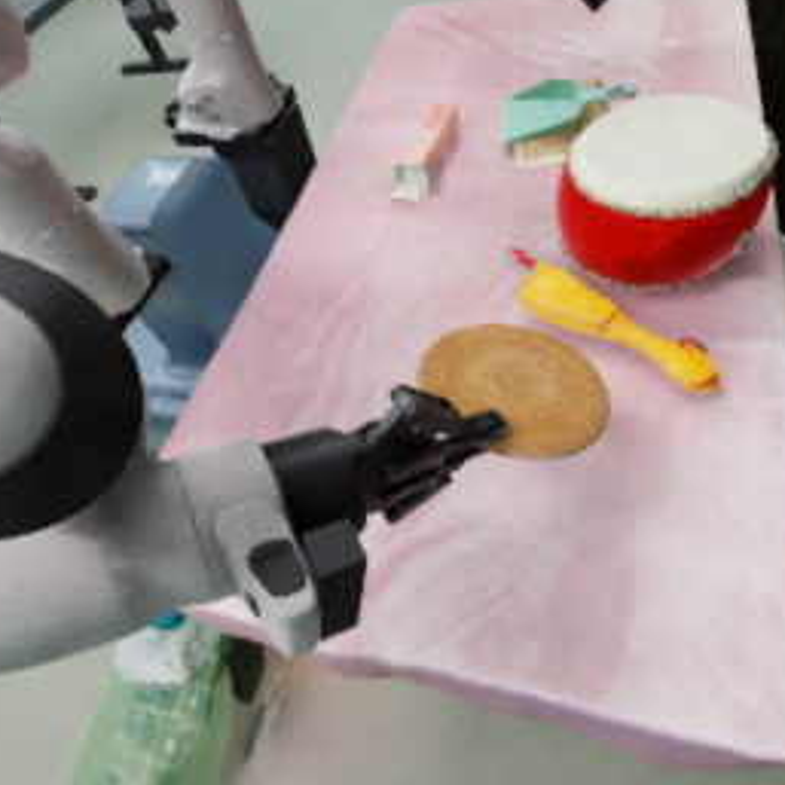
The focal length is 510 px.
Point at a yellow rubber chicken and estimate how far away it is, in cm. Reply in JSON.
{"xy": [697, 377], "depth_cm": 52.7}
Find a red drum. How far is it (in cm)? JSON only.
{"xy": [676, 181], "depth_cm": 52.9}
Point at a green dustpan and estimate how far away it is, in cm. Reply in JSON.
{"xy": [539, 114], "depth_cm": 82.7}
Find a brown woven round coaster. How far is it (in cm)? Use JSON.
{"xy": [478, 358], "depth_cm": 42.3}
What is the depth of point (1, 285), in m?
0.16
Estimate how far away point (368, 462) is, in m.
0.31
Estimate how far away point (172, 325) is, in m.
1.08
